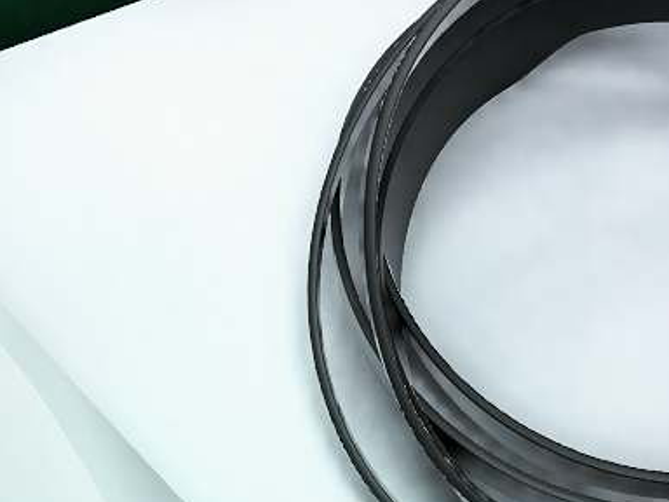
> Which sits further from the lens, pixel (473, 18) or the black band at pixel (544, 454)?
pixel (473, 18)
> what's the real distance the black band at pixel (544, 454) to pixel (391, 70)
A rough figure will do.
around 13cm
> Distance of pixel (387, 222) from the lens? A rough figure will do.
around 35cm
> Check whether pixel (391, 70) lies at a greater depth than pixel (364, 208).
yep
